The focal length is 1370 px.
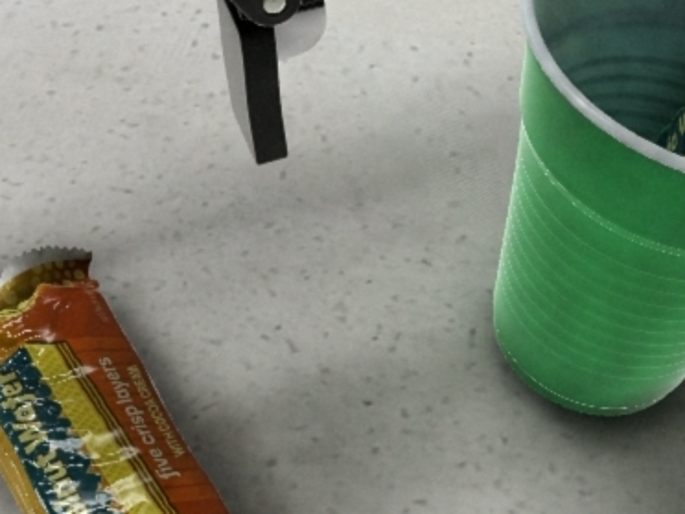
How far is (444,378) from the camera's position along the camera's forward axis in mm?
378

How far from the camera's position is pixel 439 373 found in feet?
1.243

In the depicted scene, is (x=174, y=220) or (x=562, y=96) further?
(x=174, y=220)

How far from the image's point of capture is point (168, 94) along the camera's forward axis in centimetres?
43.0

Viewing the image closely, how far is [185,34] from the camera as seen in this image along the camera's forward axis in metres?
0.447

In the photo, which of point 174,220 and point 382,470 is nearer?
point 382,470

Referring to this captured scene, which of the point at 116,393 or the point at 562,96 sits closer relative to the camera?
the point at 562,96

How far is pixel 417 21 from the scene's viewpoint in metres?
0.466

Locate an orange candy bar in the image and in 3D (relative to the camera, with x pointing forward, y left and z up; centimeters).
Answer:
[8,349], at (33.8, 8.2, -2.2)

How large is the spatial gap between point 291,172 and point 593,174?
14.1 centimetres

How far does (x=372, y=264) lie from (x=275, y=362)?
45 millimetres

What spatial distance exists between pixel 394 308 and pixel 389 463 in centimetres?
4.9

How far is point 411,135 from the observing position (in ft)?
1.419

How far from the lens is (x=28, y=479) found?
1.044ft

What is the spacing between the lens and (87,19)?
0.446 meters

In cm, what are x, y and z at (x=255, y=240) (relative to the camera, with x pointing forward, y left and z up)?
(39.9, 2.5, 0.5)

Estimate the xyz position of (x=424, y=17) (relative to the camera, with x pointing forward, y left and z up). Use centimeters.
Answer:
(46.8, -2.8, 8.3)

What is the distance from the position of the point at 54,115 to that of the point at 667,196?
208 millimetres
